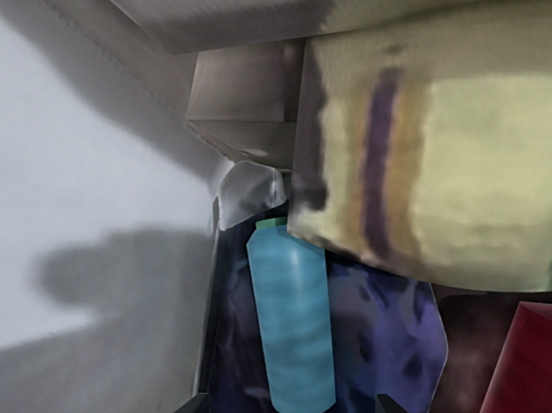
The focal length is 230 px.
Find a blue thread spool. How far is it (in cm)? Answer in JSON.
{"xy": [282, 278], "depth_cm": 13.2}
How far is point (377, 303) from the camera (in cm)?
14.0
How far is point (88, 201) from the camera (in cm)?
11.2
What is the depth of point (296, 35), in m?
0.10
